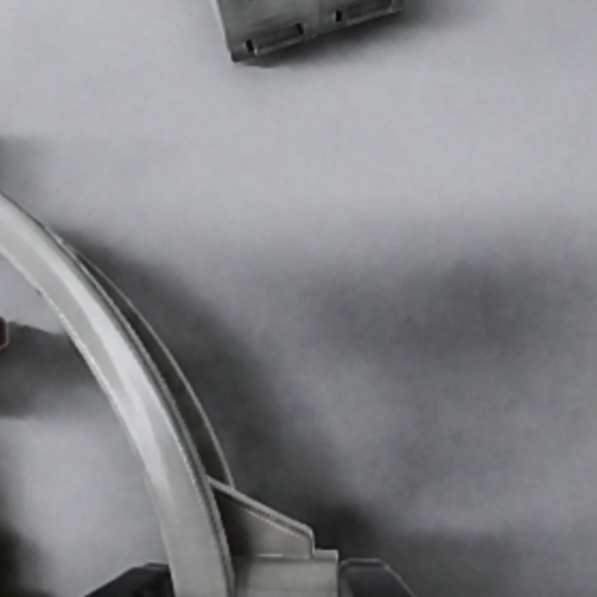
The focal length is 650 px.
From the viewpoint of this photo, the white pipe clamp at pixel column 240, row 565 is 2.8 inches away.
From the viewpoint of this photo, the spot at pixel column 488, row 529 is 3.7 inches away.
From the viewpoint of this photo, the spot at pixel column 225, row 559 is 2.6 inches away.
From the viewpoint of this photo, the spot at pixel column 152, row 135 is 4.3 inches away.
